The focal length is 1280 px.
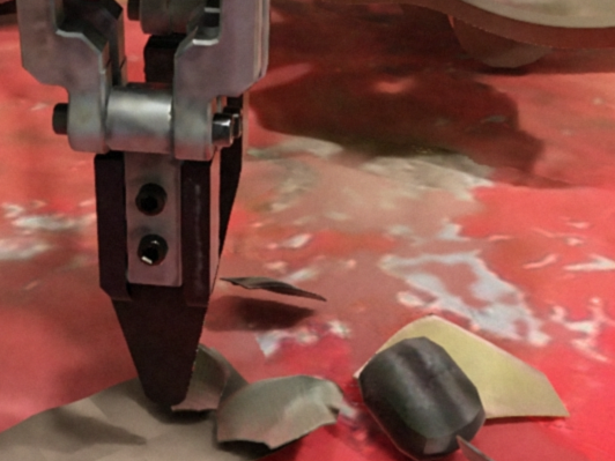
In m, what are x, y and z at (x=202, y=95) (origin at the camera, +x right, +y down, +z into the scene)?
(-0.016, -0.021, 0.197)

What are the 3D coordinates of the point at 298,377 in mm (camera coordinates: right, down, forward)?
(-2, 30, 266)

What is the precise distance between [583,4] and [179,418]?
160mm

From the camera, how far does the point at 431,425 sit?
0.852 feet

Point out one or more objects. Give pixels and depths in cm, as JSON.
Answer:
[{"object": "short black cylinder", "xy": [421, 426], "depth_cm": 26.0}, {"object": "small grey scrap", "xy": [272, 407], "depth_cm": 26.1}]

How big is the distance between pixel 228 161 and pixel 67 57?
7.7 centimetres

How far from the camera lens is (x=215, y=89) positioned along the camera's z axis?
0.646 ft

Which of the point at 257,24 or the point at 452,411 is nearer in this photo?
the point at 257,24

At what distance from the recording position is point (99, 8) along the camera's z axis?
0.671 ft

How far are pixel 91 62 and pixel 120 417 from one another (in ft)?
0.316

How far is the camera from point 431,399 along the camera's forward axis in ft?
0.861

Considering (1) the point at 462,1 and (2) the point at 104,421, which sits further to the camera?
(1) the point at 462,1

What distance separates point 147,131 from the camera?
0.199 m

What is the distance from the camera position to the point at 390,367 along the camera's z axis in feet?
0.873

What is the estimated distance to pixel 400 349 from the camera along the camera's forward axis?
270 mm

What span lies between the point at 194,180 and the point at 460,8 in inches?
6.38

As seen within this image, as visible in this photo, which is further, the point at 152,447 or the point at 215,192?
the point at 152,447

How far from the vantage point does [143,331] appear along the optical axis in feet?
0.789
